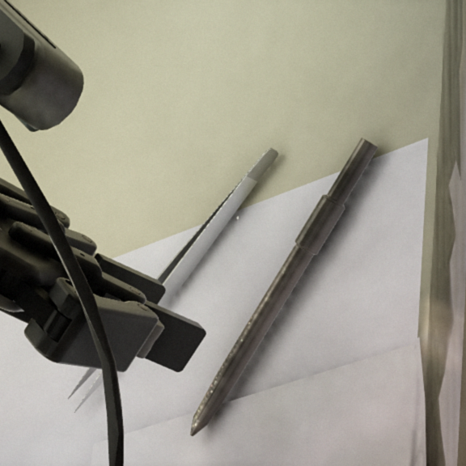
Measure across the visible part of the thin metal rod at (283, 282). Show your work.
Physical size ≈ 15.0 cm
Endpoints: (190, 435), (370, 141)
Apparent size = √((370 - 190)² + (435 - 141)²) = 345 px
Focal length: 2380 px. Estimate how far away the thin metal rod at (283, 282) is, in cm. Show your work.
Depth = focal length · physical size / apparent size = 2380 · 15.0 / 345 = 103.5 cm
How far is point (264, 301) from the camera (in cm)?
102.7
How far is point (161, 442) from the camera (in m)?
1.06
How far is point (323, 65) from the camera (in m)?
1.07
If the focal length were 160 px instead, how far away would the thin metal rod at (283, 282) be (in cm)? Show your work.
Depth = focal length · physical size / apparent size = 160 · 15.0 / 345 = 7.0 cm
